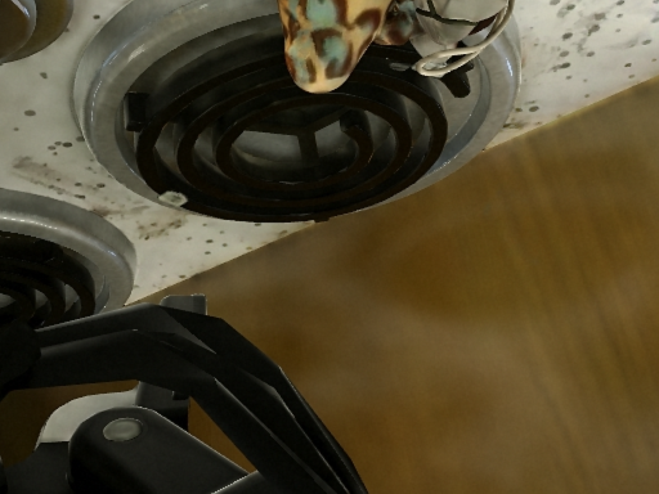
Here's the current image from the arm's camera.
(1) How much do I need to move up or down, in my own frame, to center the gripper on the stove knob at pixel 1,18 in metres? No need to be exact. Tell me briefly.
Solution: That's 0.04 m up, gripper frame.
(2) Which side of the fingers is the stove knob at pixel 1,18 on, and how far over in metres? No need to be exact. Tell me briefly.
Solution: Best guess: 0.10 m left.
(3) I need to point straight at the spot at 476,25. How much left/right, how much up/down in metres? No need to be exact. Tell me briefly.
Solution: Move the gripper 0.01 m right and 0.04 m up.
(4) Report the distance the spot at 476,25 lies ahead of the fingertips along the gripper's heading. Use metres. No need to be exact. Tell me briefly.
Solution: About 0.06 m, forward only.
(5) Would the stove knob at pixel 1,18 remain out ahead of the end effector after it moves 0.04 m forward?
Solution: yes
